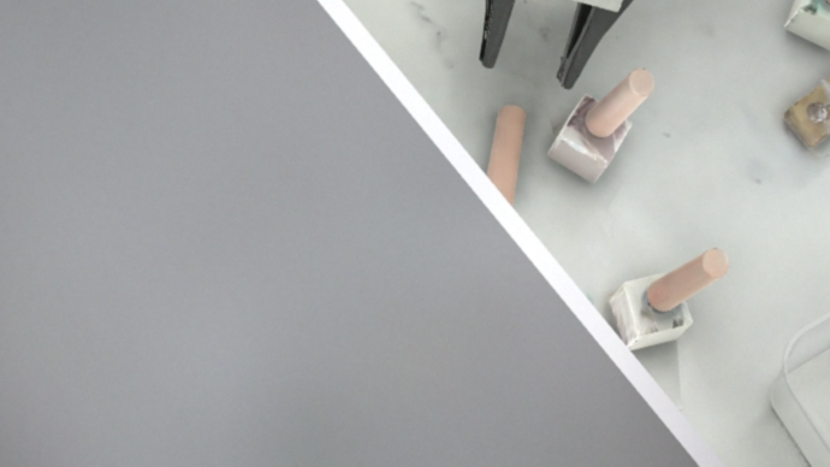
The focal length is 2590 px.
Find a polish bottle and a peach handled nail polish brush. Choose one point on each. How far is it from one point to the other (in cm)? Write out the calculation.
Polish bottle: at (573, 151), depth ≈ 126.7 cm
Peach handled nail polish brush: at (509, 131), depth ≈ 127.0 cm
Offset across the image ≈ 3.3 cm
Depth offset = 127.0 - 126.7 = 0.3 cm
Distance = √(offset across the image² + depth offset²) = √(3.3² + 0.3²) = 3.3 cm
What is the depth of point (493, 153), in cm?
126.7
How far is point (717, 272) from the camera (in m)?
1.18
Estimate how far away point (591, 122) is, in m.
1.25
